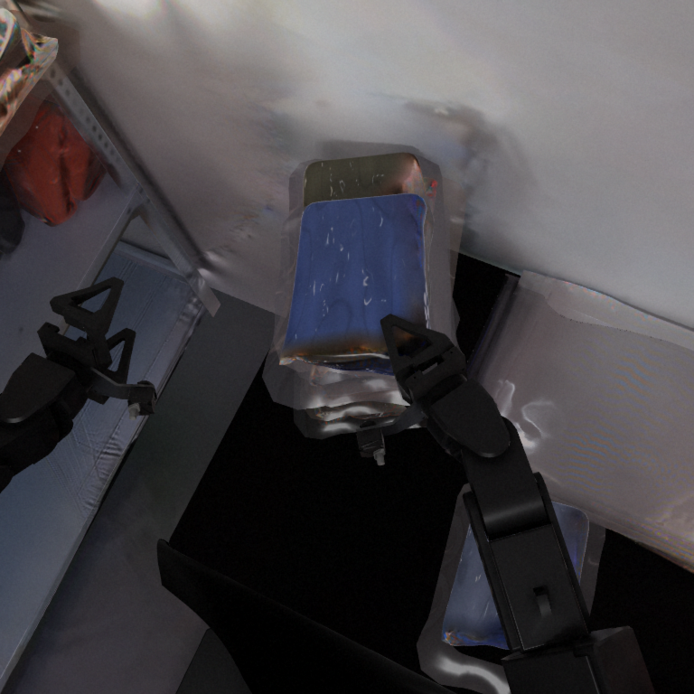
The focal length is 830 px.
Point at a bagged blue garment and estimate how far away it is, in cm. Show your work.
Location: (370, 262)
Edges: (274, 303), (450, 299)
Size in pixels = √((450 - 274)² + (303 - 299)²) = 176 px
Physical size ≈ 20.3 cm
Distance from the camera = focal length · physical size / size in pixels = 830 · 20.3 / 176 = 95.7 cm
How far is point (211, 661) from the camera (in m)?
1.60
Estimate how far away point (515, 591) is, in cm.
75.7
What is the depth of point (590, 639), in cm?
73.7
